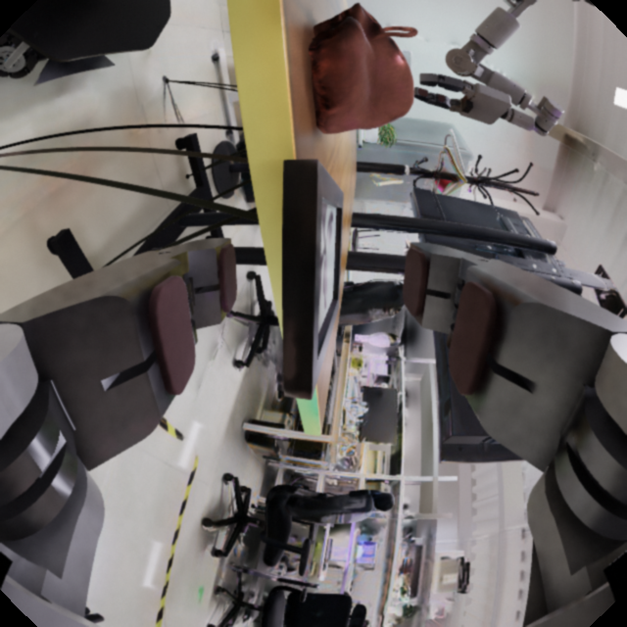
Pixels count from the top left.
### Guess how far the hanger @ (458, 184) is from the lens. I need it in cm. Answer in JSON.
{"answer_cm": 124.8}

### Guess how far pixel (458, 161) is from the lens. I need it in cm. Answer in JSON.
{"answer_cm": 120.5}

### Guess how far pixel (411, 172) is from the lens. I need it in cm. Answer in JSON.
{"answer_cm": 127.2}

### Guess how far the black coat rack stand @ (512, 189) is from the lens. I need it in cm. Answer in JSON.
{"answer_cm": 118.8}

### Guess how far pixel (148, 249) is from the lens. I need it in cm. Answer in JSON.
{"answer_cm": 81.5}

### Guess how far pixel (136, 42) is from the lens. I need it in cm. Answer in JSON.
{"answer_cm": 35.8}

